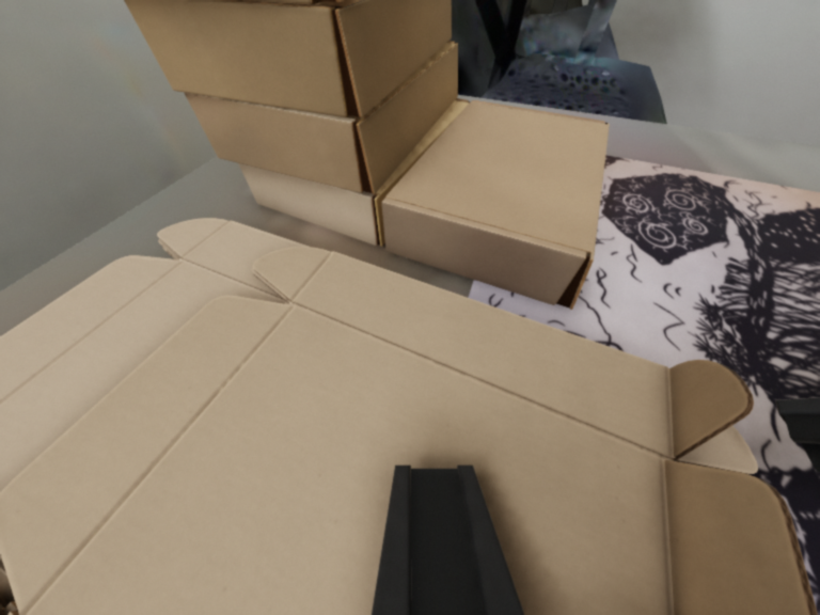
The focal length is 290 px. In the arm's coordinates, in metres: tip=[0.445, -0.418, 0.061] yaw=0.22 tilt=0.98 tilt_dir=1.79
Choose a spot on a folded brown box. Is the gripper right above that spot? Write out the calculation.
Folded brown box: at (461, 204)
Where the gripper would land: (430, 503)
Gap right in the picture: about 0.023 m
Gap up in the picture: about 0.151 m
Picture right, in the arm's axes = (cos(yaw), sin(yaw)) = (cos(0.22), sin(0.22)) = (0.976, 0.218)
Picture up, in the arm's axes = (-sin(yaw), cos(yaw)) = (-0.218, 0.976)
Move = gap right * picture right + gap up * picture up = 0.023 * (0.976, 0.218) + 0.151 * (-0.218, 0.976) = (-0.010, 0.152) m
Goal = tip + move = (0.445, -0.418) + (-0.010, 0.152) = (0.435, -0.266) m
Length of the move = sqrt((-0.010)^2 + 0.152^2) = 0.152 m
Lined up (within 0.02 m)? 0.152 >= 0.02, so no
